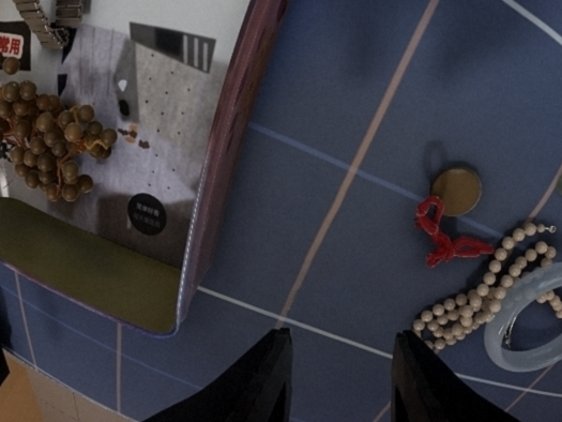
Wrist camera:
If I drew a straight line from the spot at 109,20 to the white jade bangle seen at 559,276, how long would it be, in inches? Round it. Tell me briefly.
It comes to 9 inches.
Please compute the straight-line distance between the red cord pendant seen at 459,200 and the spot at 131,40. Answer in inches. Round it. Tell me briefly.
6 inches
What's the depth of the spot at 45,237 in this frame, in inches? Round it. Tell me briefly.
Around 7 inches.
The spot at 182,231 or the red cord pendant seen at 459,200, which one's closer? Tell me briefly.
The red cord pendant seen at 459,200 is closer to the camera.
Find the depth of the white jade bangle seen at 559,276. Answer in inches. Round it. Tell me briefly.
6 inches from the camera.
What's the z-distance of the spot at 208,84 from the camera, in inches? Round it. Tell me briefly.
Depth: 6 inches.
